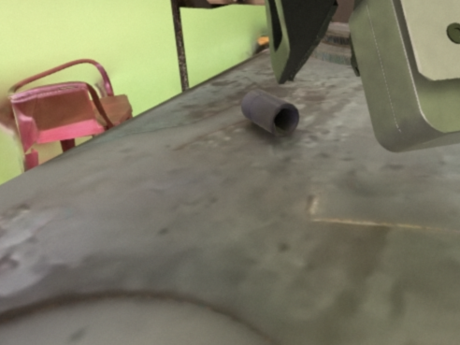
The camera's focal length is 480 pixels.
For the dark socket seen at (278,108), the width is 1.8 centimetres.
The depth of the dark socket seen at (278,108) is 25.2 centimetres.
